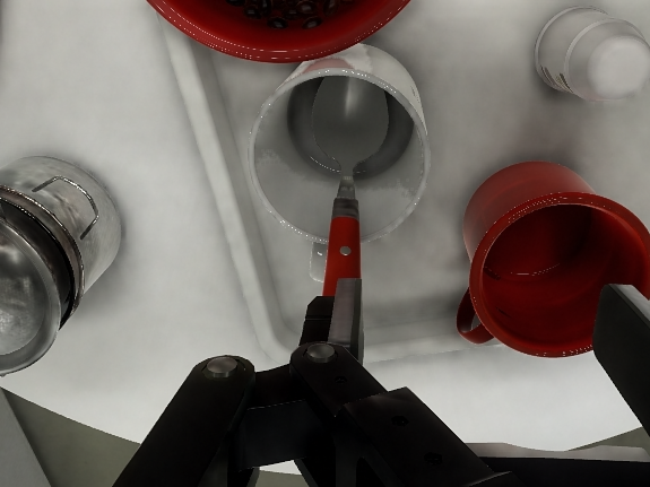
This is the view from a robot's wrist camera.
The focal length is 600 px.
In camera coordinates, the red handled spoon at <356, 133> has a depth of 32.8 cm.
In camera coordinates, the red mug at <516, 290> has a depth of 36.7 cm.
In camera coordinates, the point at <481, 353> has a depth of 42.0 cm.
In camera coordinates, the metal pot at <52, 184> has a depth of 35.2 cm.
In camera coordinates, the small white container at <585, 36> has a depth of 27.4 cm.
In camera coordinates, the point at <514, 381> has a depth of 42.7 cm.
